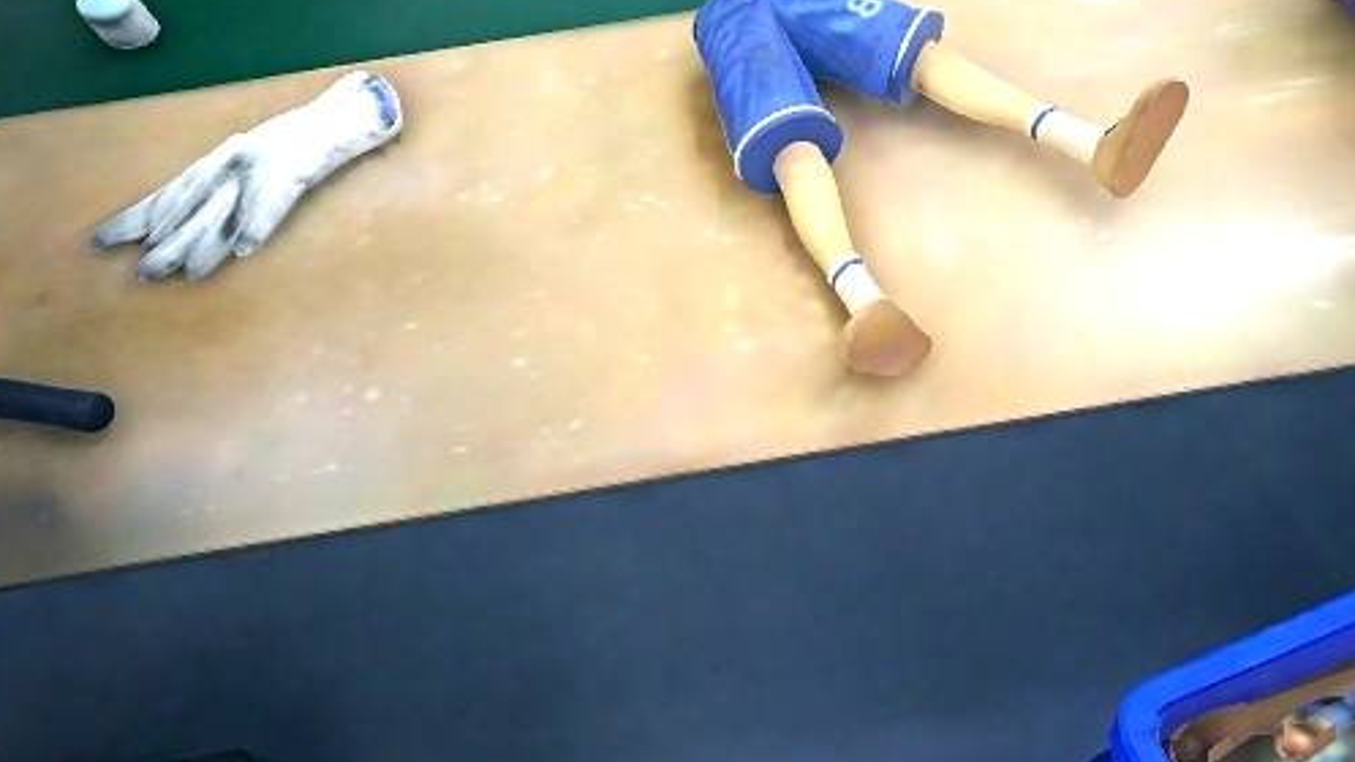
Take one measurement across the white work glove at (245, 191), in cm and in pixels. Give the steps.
Real span: about 18.4 cm
Edges: (136, 267), (394, 89)
Apparent span = sqrt((394 - 136)^2 + (267 - 89)^2) = 313 px
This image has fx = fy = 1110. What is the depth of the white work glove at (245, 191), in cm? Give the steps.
Depth = focal length * real span / apparent span = 1110 * 18.4 / 313 = 65.3 cm
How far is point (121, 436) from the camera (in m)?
0.616
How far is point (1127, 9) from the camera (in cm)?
73.0
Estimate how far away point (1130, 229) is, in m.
0.636
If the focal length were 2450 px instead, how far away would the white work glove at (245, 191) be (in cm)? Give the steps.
Depth = focal length * real span / apparent span = 2450 * 18.4 / 313 = 144.0 cm
